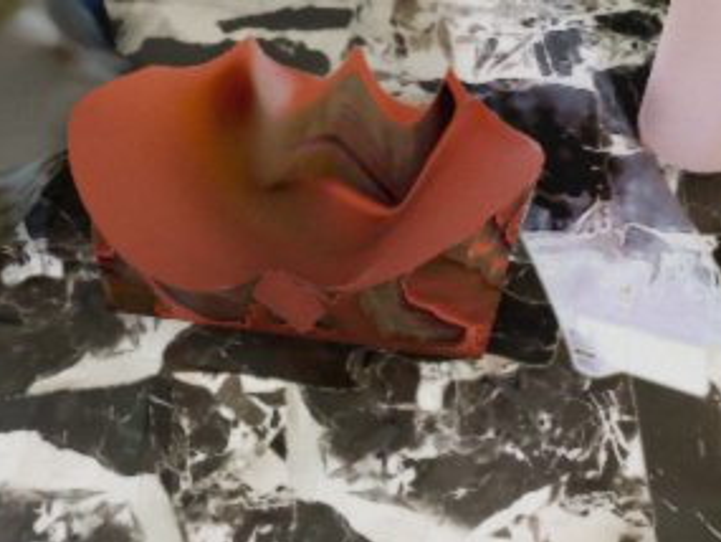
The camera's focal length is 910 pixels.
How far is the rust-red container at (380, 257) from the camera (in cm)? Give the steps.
Physical size ~ 21.9 cm
Edges: (68, 157), (525, 217)
Size in pixels = sqrt((525 - 68)**2 + (217 - 157)**2) = 461 px
Distance from the camera = focal length * physical size / size in pixels = 910 * 21.9 / 461 = 43.2 cm
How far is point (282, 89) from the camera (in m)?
0.489
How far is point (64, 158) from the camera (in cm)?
45.8
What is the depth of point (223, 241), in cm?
44.3
